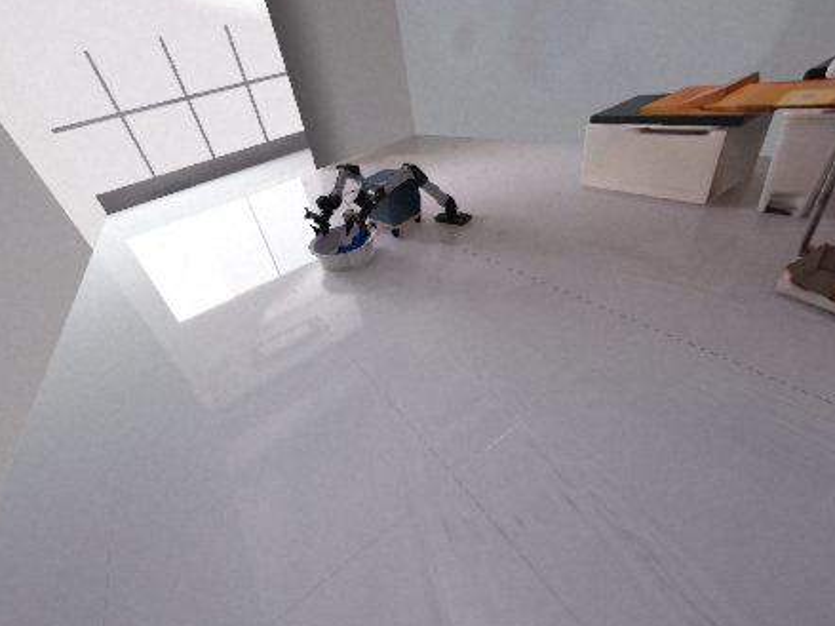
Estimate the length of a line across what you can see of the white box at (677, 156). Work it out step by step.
Actual span ≈ 34.3 cm
Edges: (675, 125), (680, 199)
Span in pixels = √((680 - 675)² + (199 - 125)²) = 74 px
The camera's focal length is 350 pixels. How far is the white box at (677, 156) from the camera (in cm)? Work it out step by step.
Distance from the camera = focal length × actual span / span in pixels = 350 × 34.3 / 74 = 162.2 cm
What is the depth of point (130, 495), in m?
1.021
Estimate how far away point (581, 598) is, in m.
0.645
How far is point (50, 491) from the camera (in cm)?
109.2
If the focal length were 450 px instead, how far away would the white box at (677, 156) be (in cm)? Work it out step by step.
Distance from the camera = focal length × actual span / span in pixels = 450 × 34.3 / 74 = 208.6 cm
